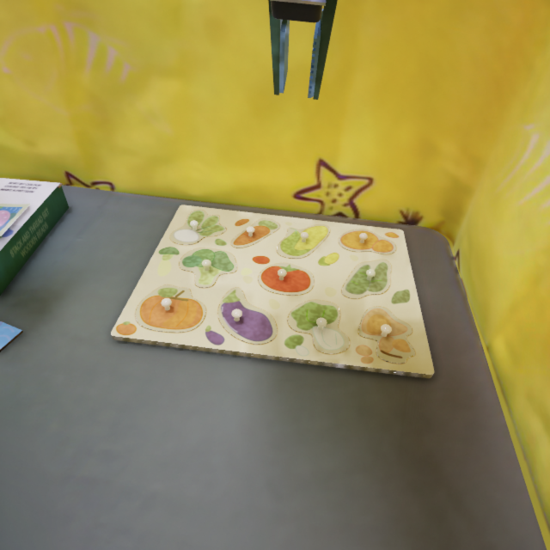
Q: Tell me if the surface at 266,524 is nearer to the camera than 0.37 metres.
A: yes
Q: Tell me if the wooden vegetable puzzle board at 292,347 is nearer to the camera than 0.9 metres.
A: yes
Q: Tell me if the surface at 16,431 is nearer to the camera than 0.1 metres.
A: no
